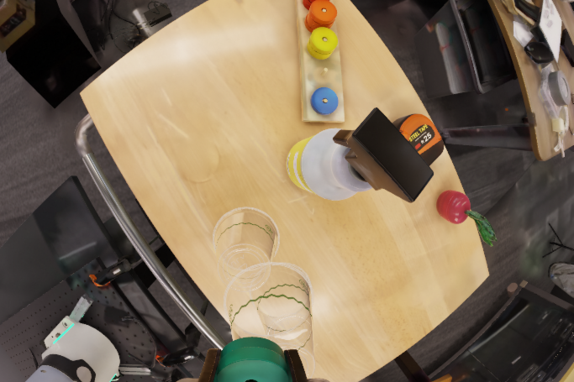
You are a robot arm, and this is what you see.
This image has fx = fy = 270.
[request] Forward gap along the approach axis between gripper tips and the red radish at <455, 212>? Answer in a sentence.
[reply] In the gripper's forward direction, the gap from the tips to the red radish at <455, 212> measures 18.9 centimeters.
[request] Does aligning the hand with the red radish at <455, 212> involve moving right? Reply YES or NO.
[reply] YES
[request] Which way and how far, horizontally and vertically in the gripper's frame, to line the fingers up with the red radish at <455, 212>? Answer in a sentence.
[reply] The alignment correction needed for the red radish at <455, 212> in the end effector's frame is 30.4 centimeters right and 6.1 centimeters up.
